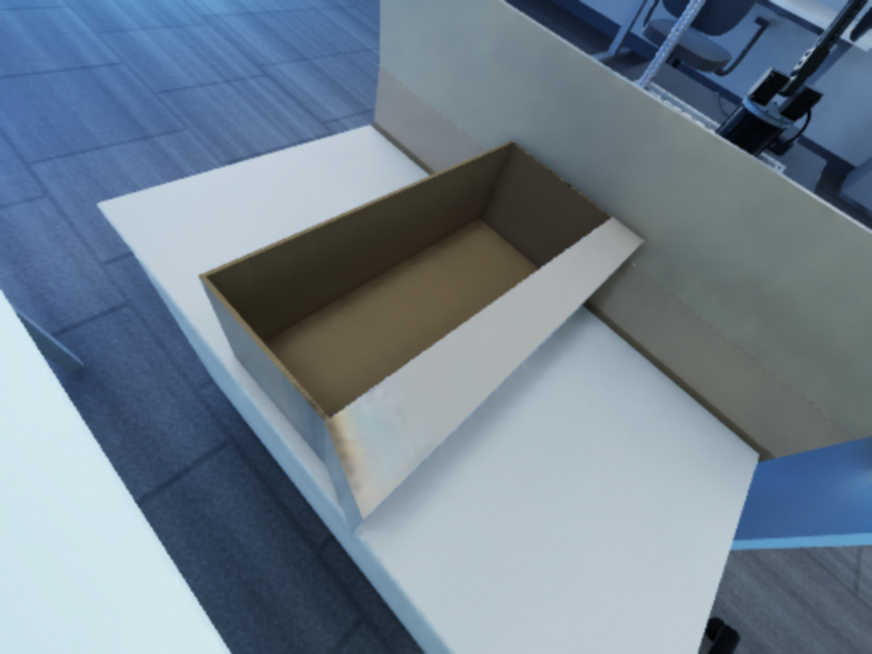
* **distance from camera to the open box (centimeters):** 54.9
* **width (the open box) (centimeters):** 23.2
